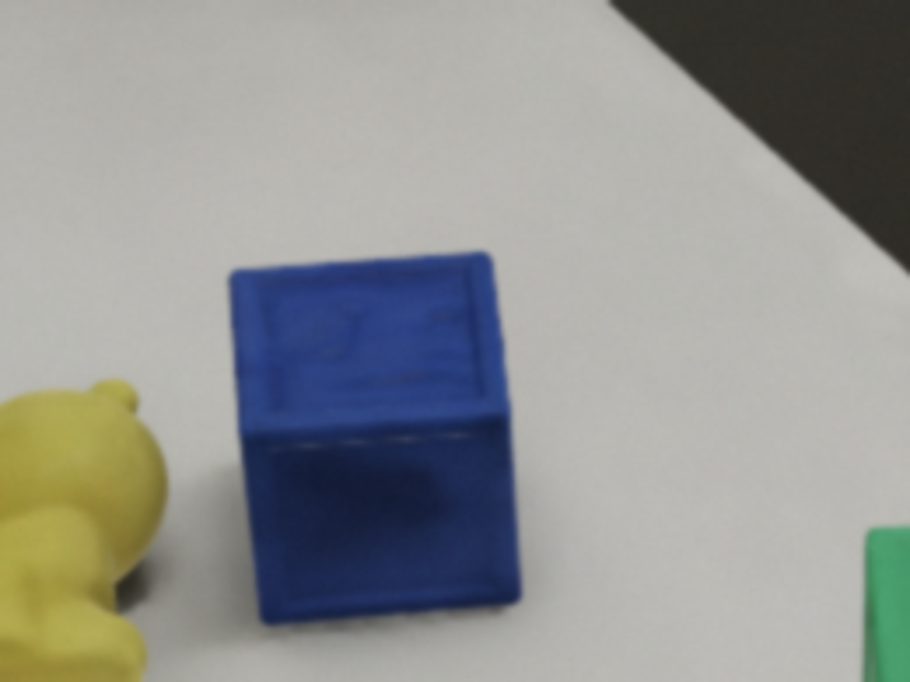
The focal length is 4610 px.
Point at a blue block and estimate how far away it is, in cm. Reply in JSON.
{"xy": [390, 368], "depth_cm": 93.7}
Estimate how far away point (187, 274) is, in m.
1.043
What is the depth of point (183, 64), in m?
1.100
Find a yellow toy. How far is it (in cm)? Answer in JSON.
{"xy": [26, 571], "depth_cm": 92.3}
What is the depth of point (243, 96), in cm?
109.2
